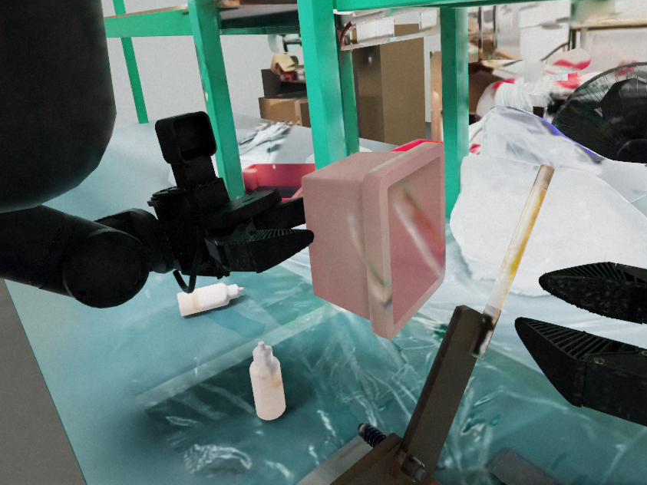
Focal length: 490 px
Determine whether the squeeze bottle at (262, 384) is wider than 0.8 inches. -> Yes
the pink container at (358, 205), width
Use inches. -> 4.8 inches
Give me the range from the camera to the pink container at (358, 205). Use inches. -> 13.9 inches
